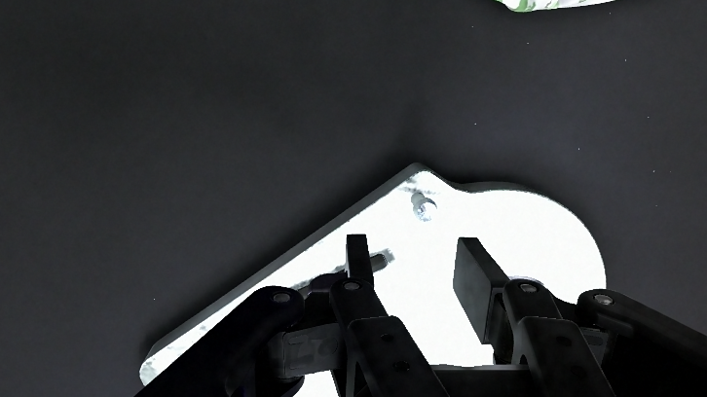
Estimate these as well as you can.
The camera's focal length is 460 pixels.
Query: How far does the hand need to go straight ahead to be even with pixel (673, 299)?
Result: about 103 mm
Query: What's the left-right separation from the fingertips to pixel (19, 373)?
Result: 229 mm to the left
Query: To center the gripper on pixel (673, 299), go left or right?
Result: right
Query: what's the forward distance to pixel (19, 373) from the fingertips along the approach axis
Result: about 97 mm
Query: wrist cam says up or down from the gripper axis for pixel (673, 299)?
Result: down
Query: Report pixel (19, 373)'s offset above or below the gripper's aim line in the tool frame.
Result: 121 mm down
